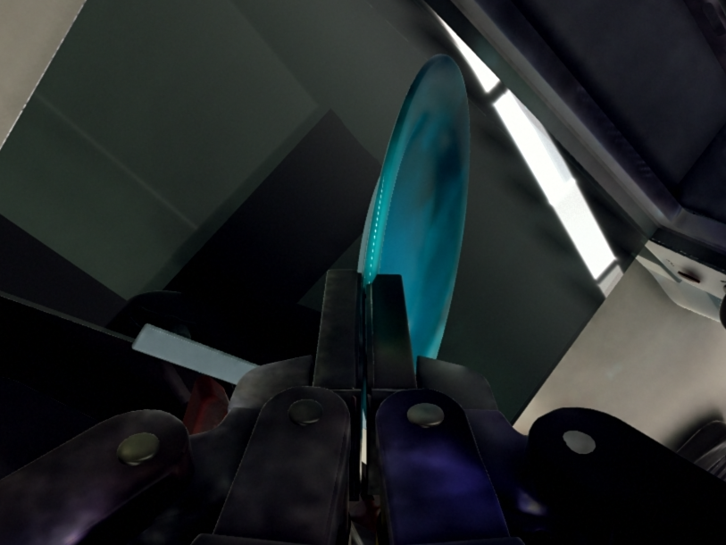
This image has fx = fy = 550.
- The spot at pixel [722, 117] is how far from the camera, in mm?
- 258 millimeters
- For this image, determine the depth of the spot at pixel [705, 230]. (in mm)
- 245 millimeters
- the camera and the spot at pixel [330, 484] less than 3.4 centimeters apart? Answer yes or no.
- no
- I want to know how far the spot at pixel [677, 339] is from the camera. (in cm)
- 39.3 centimeters
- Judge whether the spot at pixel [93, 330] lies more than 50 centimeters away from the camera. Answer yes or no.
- yes
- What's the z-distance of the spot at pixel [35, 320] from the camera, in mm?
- 959 millimeters
